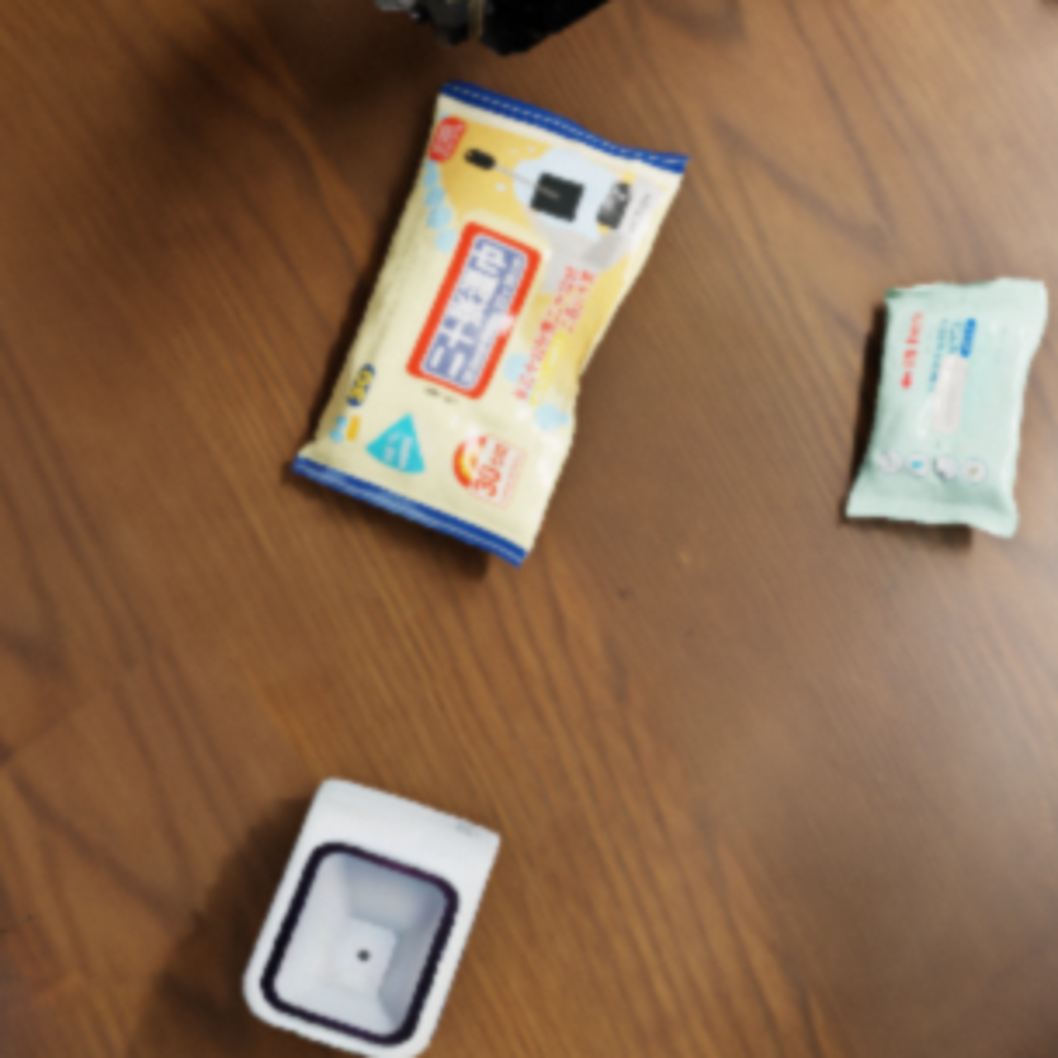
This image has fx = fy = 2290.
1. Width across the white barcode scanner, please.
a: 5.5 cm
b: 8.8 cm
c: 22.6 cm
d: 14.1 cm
b
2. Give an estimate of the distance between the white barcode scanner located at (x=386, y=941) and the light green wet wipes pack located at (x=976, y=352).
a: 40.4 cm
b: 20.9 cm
a
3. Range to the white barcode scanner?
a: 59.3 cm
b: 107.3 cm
b
